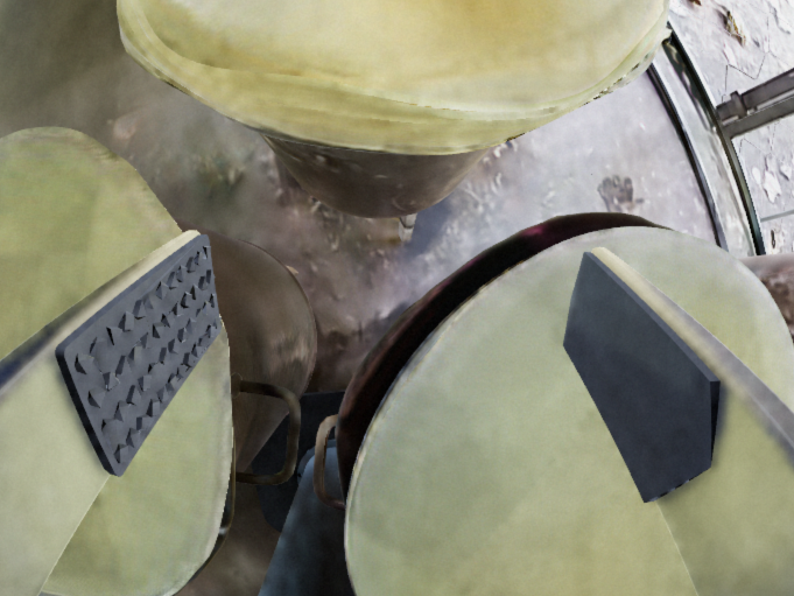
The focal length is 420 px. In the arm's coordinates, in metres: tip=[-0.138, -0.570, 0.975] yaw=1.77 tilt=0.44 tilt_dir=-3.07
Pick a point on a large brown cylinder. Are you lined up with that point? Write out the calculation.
Large brown cylinder: pixel (373, 423)
Where the gripper would land: (374, 290)
Offset right in the image ≈ -0.001 m
Offset up in the image ≈ -0.076 m
Image right, in the arm's axes = (cos(yaw), sin(yaw)) = (cos(1.77), sin(1.77)) = (-0.198, 0.980)
Image up, in the arm's axes = (-sin(yaw), cos(yaw)) = (-0.980, -0.198)
Move = offset right × image right + offset up × image up = -0.001 × (-0.198, 0.980) + (-0.076) × (-0.980, -0.198) = (0.075, 0.014) m
Target = tip + move = (-0.138, -0.570) + (0.075, 0.014) = (-0.063, -0.556) m
Distance to move = √(0.075² + 0.014²) = 0.076 m
Lined up (within 0.02 m)? 0.076 ≥ 0.02, so no
